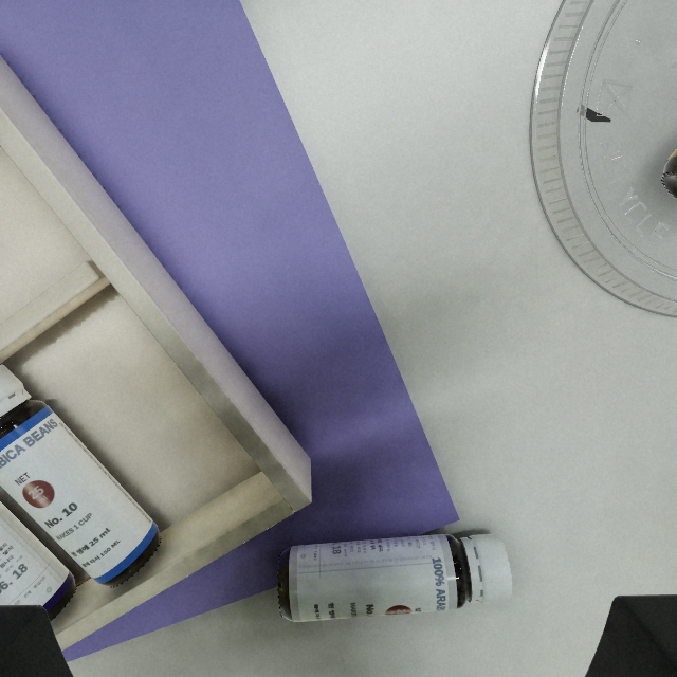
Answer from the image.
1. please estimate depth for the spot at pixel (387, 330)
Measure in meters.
0.162 m.
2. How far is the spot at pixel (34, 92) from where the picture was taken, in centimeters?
14.2 cm.
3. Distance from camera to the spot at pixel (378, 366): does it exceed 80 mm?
Yep.
